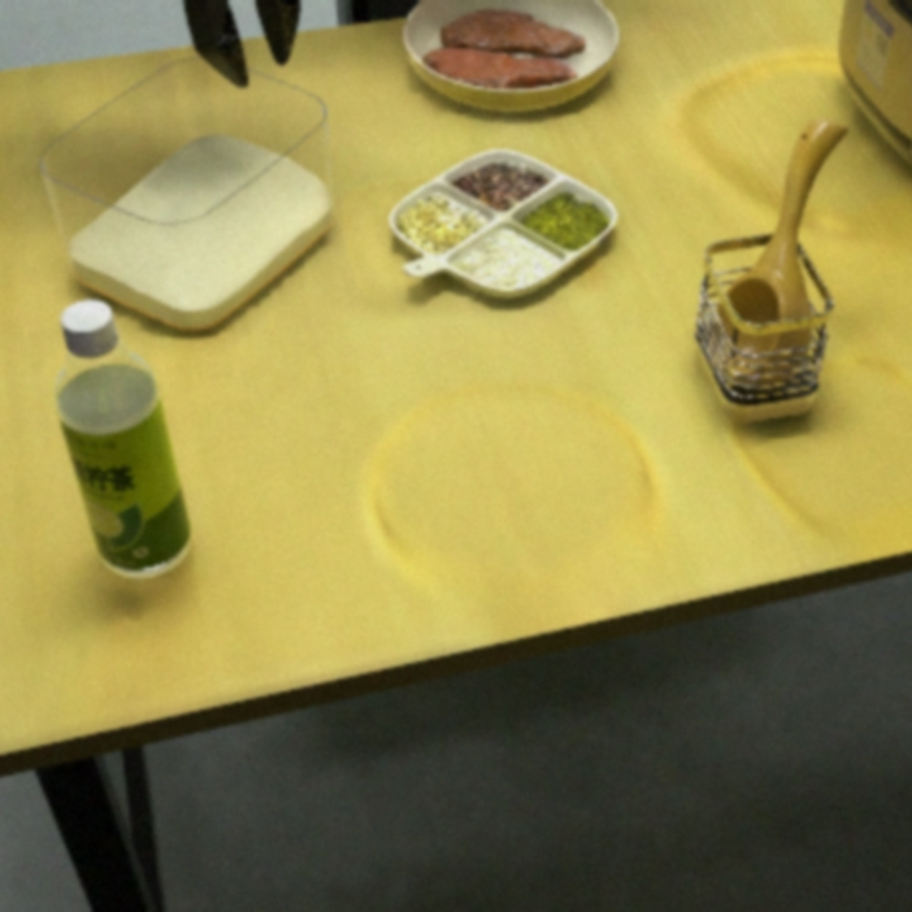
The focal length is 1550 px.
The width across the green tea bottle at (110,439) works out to six centimetres.
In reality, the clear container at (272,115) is twenty-five centimetres wide.
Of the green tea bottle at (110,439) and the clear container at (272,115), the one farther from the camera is the clear container.
